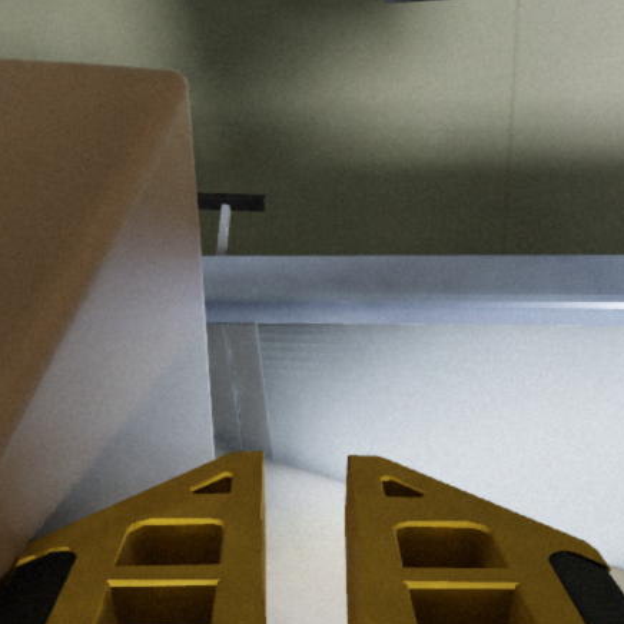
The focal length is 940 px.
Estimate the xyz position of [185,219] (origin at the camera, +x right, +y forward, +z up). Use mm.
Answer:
(-23, 169, 17)

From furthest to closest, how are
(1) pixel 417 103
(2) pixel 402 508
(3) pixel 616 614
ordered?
(1) pixel 417 103 > (2) pixel 402 508 > (3) pixel 616 614

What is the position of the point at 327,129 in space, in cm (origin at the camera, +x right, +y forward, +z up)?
(1.7, 102.5, 20.1)

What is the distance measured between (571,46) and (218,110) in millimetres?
378

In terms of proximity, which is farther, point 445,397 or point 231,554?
point 445,397

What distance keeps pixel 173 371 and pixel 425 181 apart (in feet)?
2.983

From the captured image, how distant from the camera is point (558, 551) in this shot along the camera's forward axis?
0.329ft

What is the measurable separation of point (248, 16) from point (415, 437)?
0.754 m

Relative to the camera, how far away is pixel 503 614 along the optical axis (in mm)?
96

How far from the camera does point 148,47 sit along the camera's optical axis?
0.990 meters

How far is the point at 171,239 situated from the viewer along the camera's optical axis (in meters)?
0.159

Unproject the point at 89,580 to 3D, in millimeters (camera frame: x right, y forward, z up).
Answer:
(-22, 93, -27)

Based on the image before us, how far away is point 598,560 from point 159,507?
0.159ft

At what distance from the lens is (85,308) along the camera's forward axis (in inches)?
4.51

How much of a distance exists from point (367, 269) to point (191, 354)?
104 mm

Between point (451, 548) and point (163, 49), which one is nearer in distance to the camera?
point (451, 548)

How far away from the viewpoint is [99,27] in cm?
98.2

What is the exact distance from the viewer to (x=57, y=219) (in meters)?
0.121

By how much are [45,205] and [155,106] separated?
0.116 ft

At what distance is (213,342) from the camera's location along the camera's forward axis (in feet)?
0.919

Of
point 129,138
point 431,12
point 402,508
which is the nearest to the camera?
point 402,508

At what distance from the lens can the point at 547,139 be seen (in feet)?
3.302

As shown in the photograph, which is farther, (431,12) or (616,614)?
(431,12)
